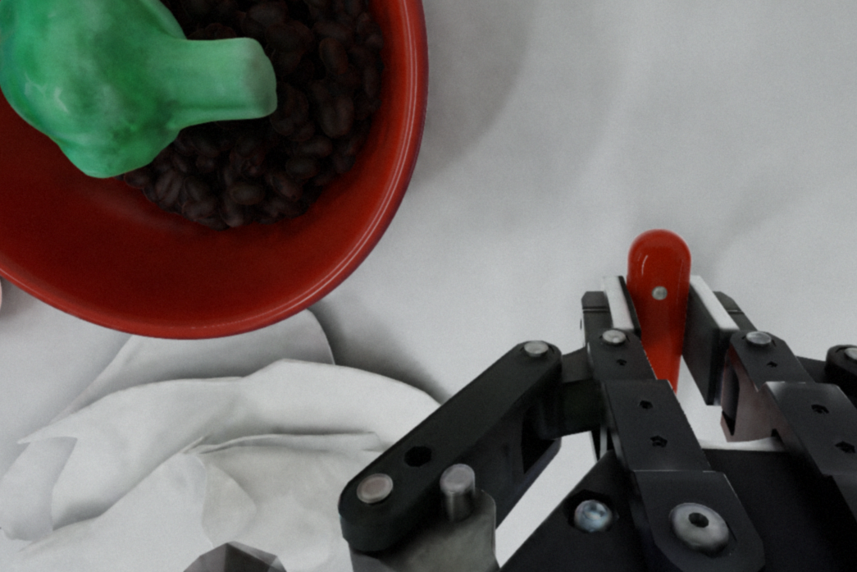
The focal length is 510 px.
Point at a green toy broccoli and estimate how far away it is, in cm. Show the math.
Location: (135, 66)
Endpoints: (79, 169), (163, 4)
Size in pixels = √((163 − 79)² + (169 − 4)²) = 185 px
True size ≈ 5.0 cm
Distance from the camera = focal length × true size / size in pixels = 510 × 5.0 / 185 = 13.8 cm
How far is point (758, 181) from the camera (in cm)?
18.4
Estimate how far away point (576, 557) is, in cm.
7.0
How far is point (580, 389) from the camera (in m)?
0.11
